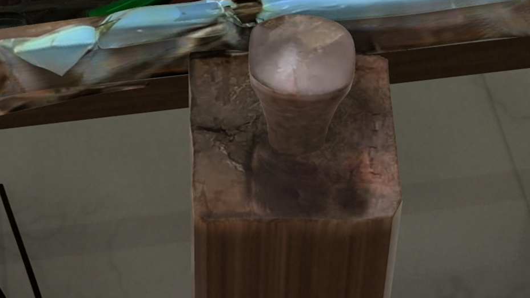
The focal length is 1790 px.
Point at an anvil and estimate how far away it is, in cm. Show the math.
Location: (305, 76)
Endpoints: (302, 14), (302, 154)
Apparent size = 154 - 14 = 140 px
Real size ≈ 10.1 cm
Distance = focal length · real size / apparent size = 1790 · 10.1 / 140 = 129.1 cm
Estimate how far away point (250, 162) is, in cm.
127.5
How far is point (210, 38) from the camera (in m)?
1.344
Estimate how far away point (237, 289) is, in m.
1.298
